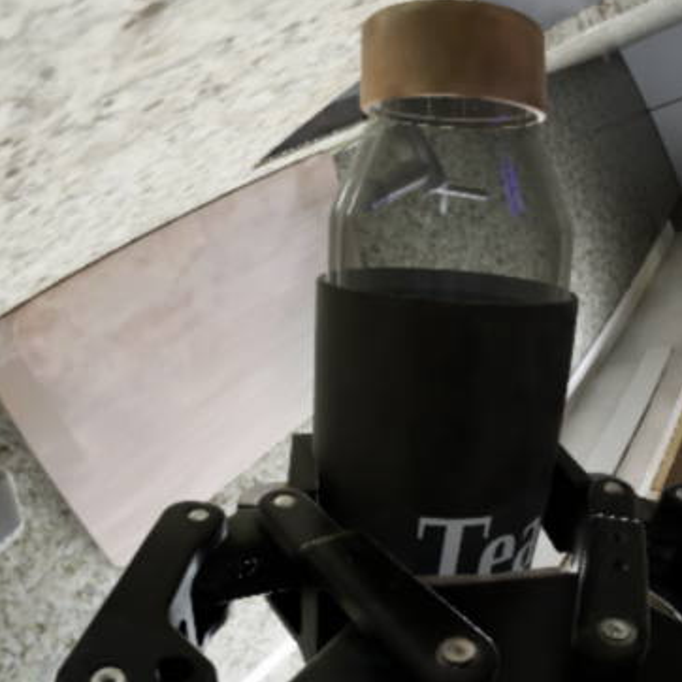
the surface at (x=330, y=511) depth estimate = 5.3 in
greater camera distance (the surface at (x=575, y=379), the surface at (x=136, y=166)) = the surface at (x=575, y=379)
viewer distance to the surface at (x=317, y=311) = 5.3 in
